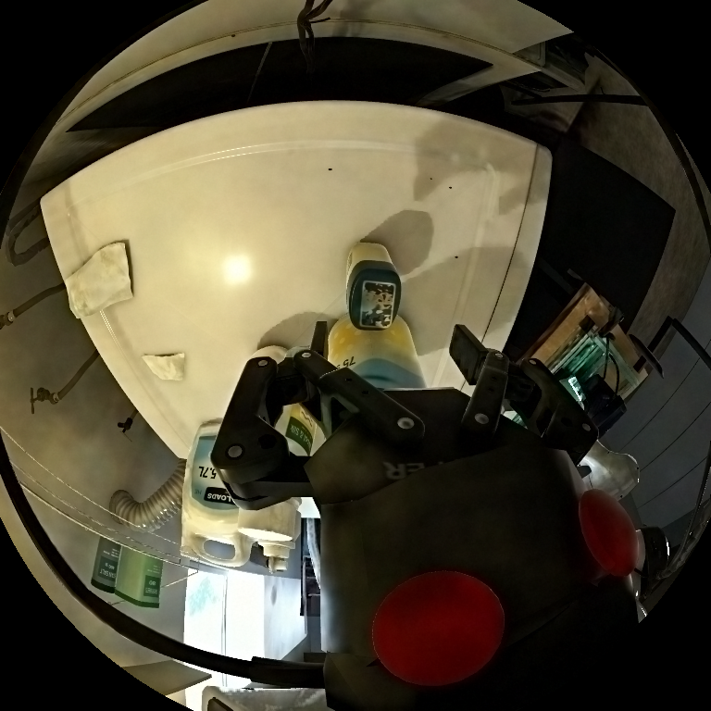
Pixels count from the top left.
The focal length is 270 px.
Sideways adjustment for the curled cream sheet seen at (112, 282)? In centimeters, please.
left by 33.2 centimeters
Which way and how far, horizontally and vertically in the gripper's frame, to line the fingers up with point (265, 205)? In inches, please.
left by 4.2 inches / up by 3.3 inches
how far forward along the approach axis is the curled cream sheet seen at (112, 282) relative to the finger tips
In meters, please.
0.112 meters
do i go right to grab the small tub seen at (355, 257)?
no
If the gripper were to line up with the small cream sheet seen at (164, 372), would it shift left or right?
left
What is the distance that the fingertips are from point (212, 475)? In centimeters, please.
40.3 centimeters
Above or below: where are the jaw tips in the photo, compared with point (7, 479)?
above
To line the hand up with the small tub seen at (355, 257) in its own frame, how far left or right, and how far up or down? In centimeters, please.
left by 1.8 centimeters / up by 3.1 centimeters
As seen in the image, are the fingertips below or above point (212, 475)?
above
